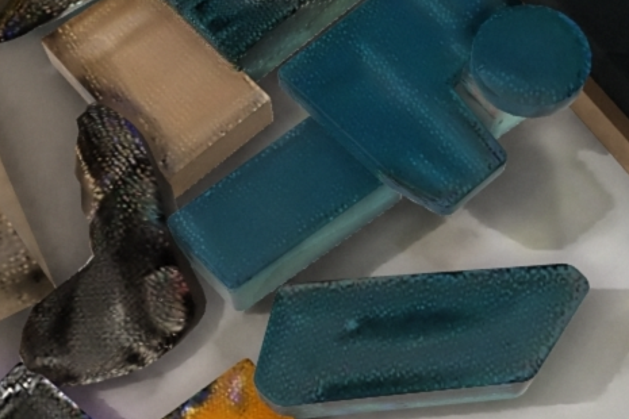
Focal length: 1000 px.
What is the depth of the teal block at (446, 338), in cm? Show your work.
Physical size ≈ 9.6 cm
Edge pixels: (259, 353), (565, 329)
Apparent size = √((565 - 259)² + (353 - 329)²) = 307 px
Distance from the camera = focal length × physical size / apparent size = 1000 × 9.6 / 307 = 31.3 cm
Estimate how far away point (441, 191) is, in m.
0.319
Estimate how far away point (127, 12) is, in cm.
39.0
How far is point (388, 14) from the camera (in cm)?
34.3
